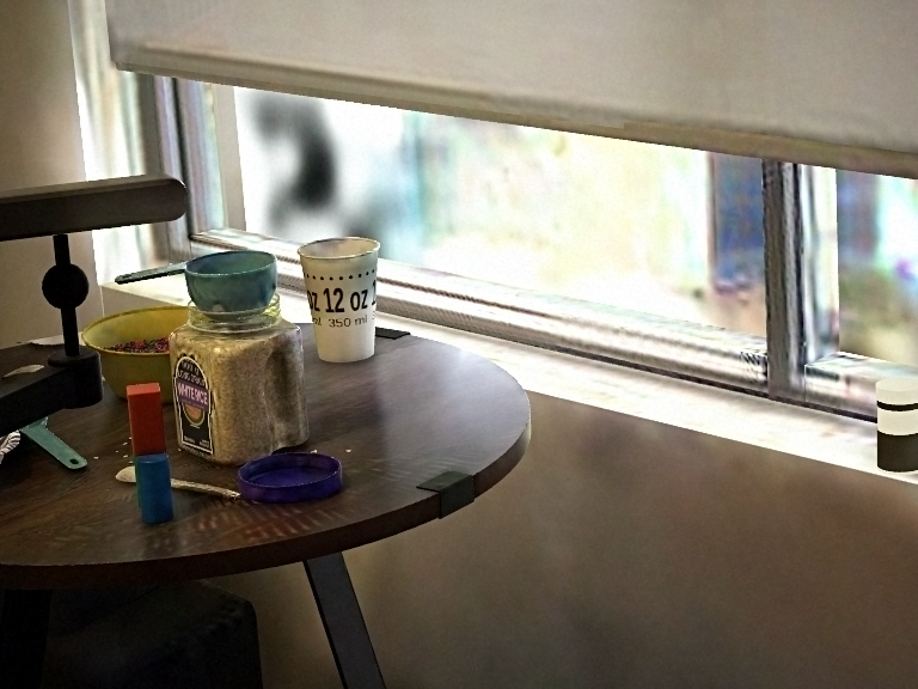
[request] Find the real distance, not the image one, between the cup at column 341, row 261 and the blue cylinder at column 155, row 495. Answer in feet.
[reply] 1.7 ft
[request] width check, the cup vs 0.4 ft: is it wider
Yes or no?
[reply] no
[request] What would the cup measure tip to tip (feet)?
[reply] 0.5 ft
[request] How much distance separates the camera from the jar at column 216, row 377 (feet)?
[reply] 7.9 ft
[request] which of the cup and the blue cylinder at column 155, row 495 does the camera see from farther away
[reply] the cup
